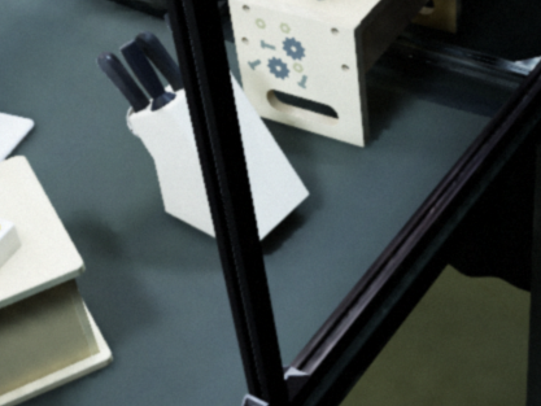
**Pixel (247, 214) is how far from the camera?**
About 768 mm from the camera.

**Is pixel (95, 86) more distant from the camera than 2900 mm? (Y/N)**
N

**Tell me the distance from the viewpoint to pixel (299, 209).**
Somewhere near 1079 mm.

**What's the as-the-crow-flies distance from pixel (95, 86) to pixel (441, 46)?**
344 mm

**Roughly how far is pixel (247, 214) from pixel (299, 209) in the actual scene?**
I get 314 mm.

